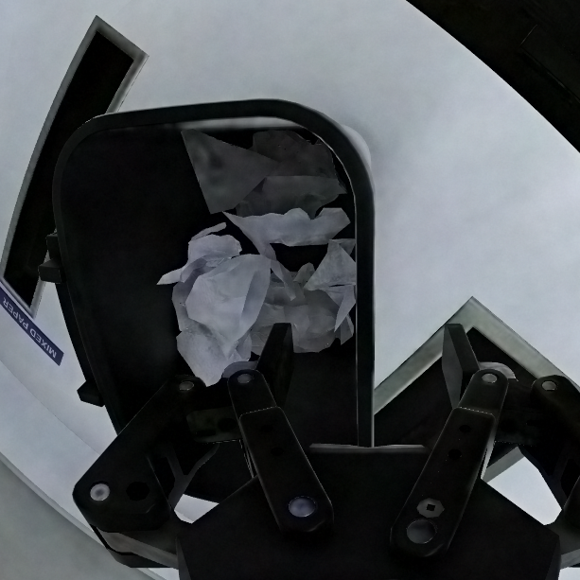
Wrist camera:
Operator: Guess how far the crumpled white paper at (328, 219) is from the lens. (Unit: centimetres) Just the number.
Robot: 22.2
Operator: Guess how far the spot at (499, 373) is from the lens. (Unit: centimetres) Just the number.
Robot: 12.2
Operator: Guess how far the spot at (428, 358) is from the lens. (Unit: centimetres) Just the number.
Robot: 32.4
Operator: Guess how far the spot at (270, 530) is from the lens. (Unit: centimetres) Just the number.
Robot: 8.3
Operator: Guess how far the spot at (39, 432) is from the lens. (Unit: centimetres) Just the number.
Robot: 47.6
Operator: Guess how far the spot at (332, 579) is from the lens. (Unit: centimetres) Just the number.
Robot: 7.1
